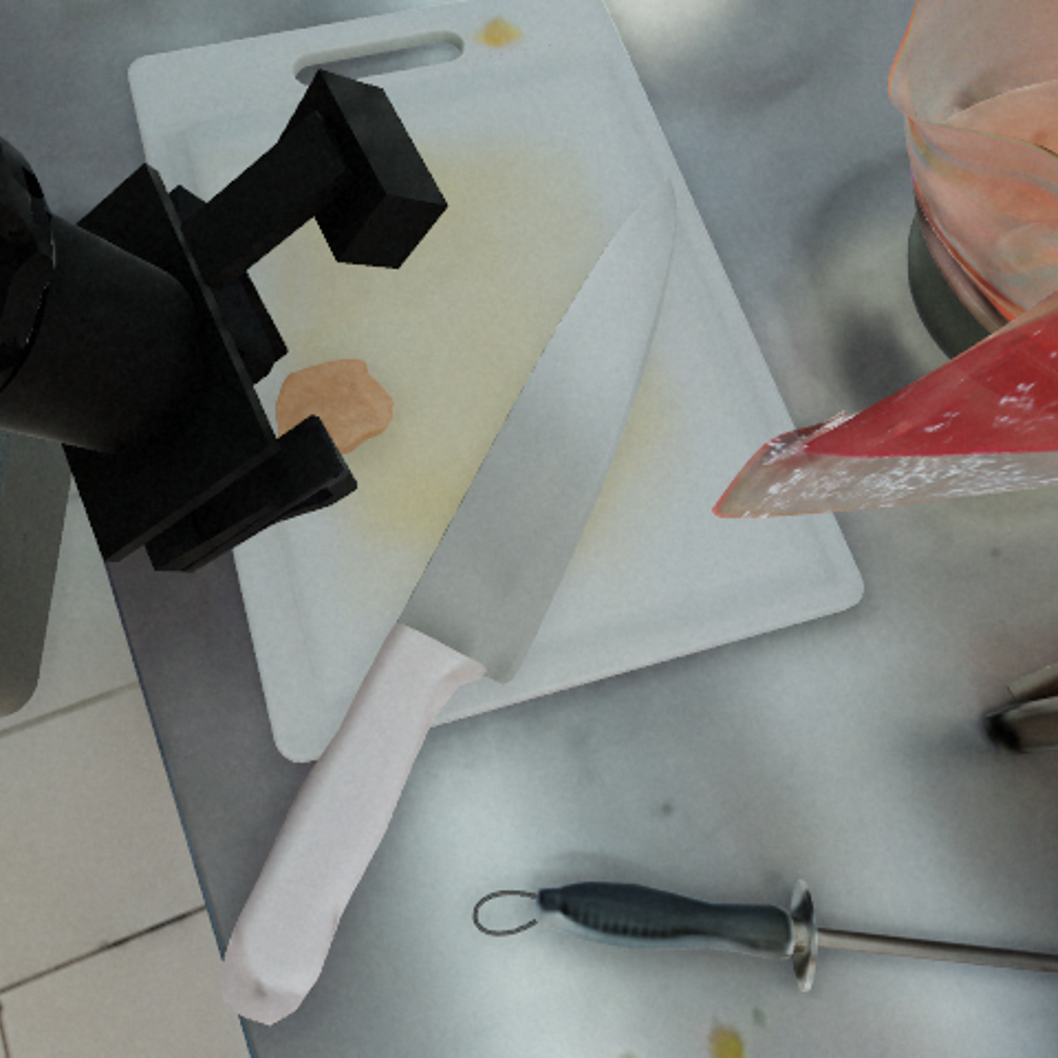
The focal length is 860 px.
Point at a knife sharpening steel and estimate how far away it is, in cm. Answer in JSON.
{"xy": [649, 918], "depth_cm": 30.1}
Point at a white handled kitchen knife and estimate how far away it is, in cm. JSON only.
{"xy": [278, 924], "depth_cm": 29.0}
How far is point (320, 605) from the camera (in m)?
0.34
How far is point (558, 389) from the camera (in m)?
0.37
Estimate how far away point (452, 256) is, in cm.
39.6
